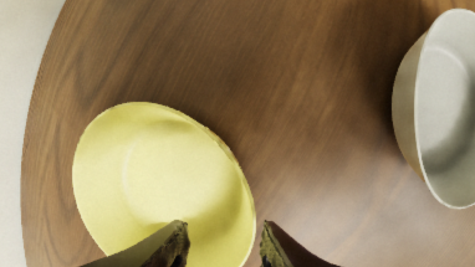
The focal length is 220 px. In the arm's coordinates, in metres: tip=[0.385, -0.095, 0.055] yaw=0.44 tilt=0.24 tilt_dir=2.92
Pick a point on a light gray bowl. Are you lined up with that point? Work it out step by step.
Light gray bowl: pixel (459, 127)
Spot straight below the gripper: (242, 186)
Gap right in the image: about 0.173 m
Gap up in the image: about 0.039 m
Image right, in the arm's axes = (cos(yaw), sin(yaw)) = (cos(0.44), sin(0.44)) = (0.905, 0.426)
Image up, in the arm's axes = (-sin(yaw), cos(yaw)) = (-0.426, 0.905)
Move = gap right * image right + gap up * image up = 0.173 * (0.905, 0.426) + 0.039 * (-0.426, 0.905) = (0.140, 0.109) m
Target = tip + move = (0.385, -0.095) + (0.140, 0.109) = (0.525, 0.014) m
Length of the move = sqrt(0.140^2 + 0.109^2) = 0.177 m
Lined up (within 0.02 m)? 0.177 >= 0.02, so no
